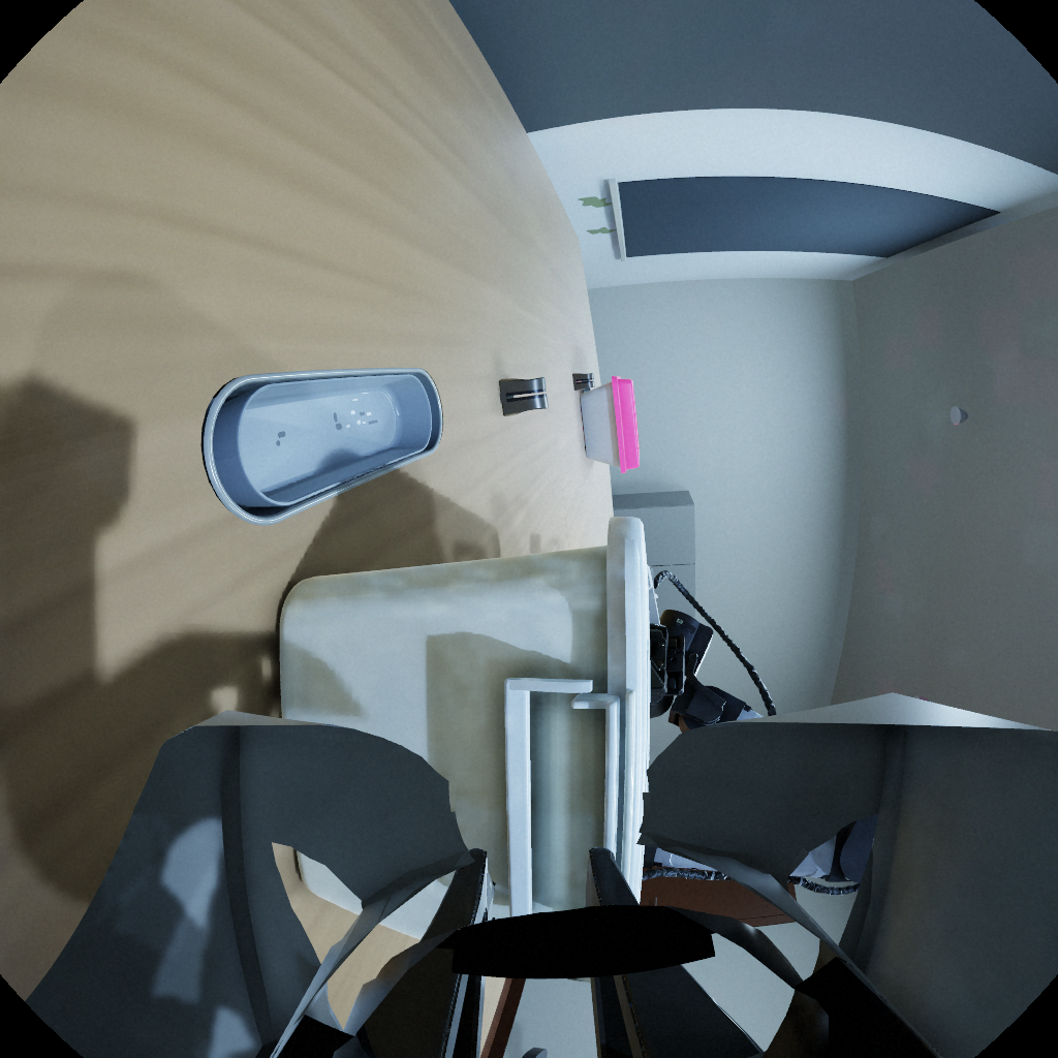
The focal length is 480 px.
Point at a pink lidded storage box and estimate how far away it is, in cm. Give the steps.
Pixel: (620, 442)
Opposite edges: (605, 383), (613, 465)
Size in pixels = sqrt((613 - 605)**2 + (465 - 383)**2) = 82 px
True size ~ 20.9 cm
Depth = focal length * true size / size in pixels = 480 * 20.9 / 82 = 122.3 cm
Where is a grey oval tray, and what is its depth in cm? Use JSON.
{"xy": [371, 422], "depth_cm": 30.7}
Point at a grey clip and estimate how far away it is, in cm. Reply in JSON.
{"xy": [509, 384], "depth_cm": 50.1}
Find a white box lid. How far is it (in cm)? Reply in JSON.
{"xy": [626, 784], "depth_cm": 11.5}
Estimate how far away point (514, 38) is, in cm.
52.0
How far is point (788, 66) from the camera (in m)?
0.55
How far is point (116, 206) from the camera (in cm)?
9.0
